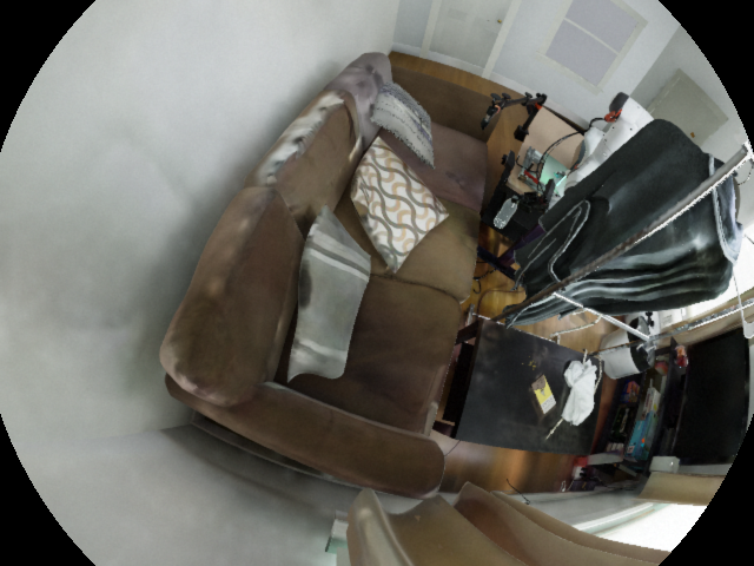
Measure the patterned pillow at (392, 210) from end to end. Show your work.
Real size: about 42.1 cm
Endpoints: (354, 172), (421, 239)
Size in the image = sqrt((421 - 354)^2 + (239 - 172)^2) = 95 px
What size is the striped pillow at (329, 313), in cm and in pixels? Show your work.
Real size: about 58.0 cm
Endpoints: (322, 376), (340, 223)
Size in the image = sqrt((340 - 322)^2 + (376 - 223)^2) = 154 px
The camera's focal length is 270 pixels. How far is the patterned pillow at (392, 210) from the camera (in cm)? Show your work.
Distance = focal length * real size / size in the image = 270 * 42.1 / 95 = 119.7 cm
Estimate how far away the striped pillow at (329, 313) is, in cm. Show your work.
Distance = focal length * real size / size in the image = 270 * 58.0 / 154 = 101.7 cm
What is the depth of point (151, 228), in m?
0.674
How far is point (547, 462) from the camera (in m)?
1.350
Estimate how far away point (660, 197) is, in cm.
37.8
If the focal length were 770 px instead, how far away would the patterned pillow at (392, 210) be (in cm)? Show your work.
Distance = focal length * real size / size in the image = 770 * 42.1 / 95 = 341.2 cm
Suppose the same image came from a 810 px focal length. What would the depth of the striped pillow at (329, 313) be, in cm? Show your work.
Distance = focal length * real size / size in the image = 810 * 58.0 / 154 = 305.1 cm
